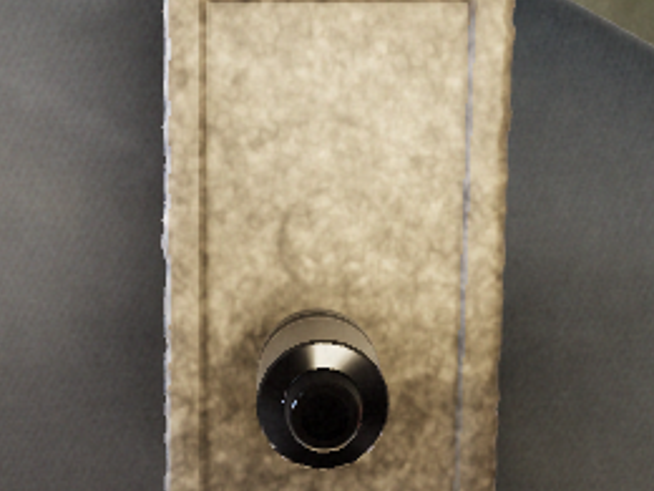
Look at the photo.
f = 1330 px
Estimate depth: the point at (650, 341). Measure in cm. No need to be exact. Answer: approx. 26 centimetres
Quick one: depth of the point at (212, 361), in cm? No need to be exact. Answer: approx. 20 centimetres
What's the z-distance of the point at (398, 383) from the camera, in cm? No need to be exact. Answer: approx. 20 centimetres
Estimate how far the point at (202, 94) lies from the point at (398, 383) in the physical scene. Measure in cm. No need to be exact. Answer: approx. 5 centimetres
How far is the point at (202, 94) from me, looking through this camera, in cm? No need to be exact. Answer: approx. 19 centimetres
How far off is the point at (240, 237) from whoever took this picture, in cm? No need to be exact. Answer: approx. 20 centimetres
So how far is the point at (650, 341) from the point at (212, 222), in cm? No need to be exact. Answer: approx. 11 centimetres
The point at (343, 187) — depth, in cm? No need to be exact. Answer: approx. 20 centimetres
